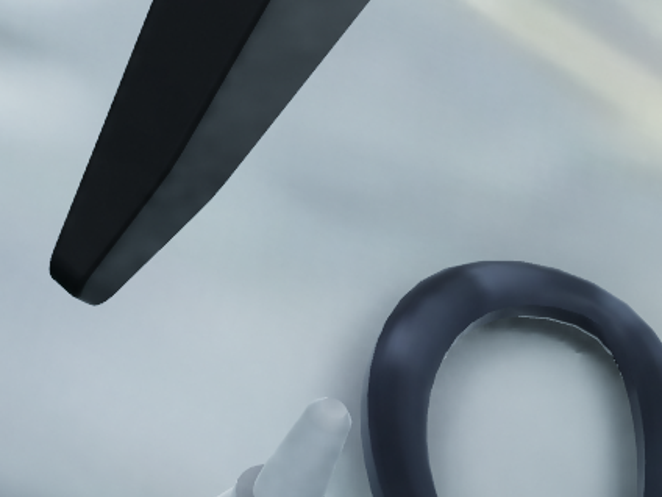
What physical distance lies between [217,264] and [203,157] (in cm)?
15.4

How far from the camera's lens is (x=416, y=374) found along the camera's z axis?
54.7cm

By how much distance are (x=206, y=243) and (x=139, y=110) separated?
6.38 inches

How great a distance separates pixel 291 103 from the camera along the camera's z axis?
0.592 meters

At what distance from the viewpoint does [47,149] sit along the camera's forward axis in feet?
1.859

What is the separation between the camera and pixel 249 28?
0.400m

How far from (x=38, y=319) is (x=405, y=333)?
0.046m

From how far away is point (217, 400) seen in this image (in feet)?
1.787

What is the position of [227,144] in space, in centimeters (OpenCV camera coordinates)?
(-1.0, -1.0, 41.4)

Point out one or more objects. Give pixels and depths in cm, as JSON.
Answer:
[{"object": "black-handled scissors", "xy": [469, 291], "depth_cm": 56.3}]

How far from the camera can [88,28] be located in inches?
23.11

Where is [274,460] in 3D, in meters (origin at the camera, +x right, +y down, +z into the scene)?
(-0.006, 0.021, 0.428)

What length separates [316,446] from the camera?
42.4cm

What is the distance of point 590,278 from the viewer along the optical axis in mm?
589
